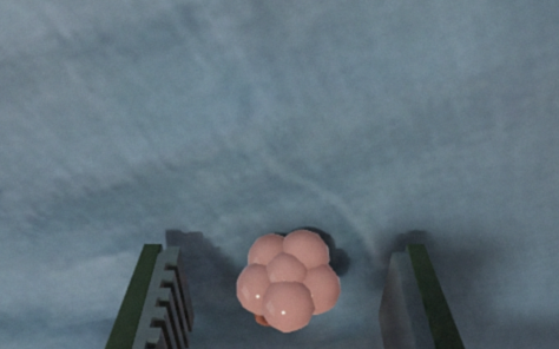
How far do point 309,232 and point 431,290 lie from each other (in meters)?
0.026

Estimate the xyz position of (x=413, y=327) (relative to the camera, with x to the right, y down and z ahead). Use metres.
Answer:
(0.023, 0.026, 0.078)

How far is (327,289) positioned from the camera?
0.090 metres

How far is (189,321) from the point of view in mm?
101

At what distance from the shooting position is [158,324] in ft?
0.264

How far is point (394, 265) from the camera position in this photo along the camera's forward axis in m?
0.090

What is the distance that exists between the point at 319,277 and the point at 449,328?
0.084ft

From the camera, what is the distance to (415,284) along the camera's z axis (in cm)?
8.5

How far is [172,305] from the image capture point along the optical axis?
8.5cm

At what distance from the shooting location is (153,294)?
8.3 centimetres

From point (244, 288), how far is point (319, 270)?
15 millimetres

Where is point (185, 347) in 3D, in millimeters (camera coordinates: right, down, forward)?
(-20, 38, 100)

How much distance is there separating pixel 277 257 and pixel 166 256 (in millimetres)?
22

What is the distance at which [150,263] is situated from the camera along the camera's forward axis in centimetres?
8.8
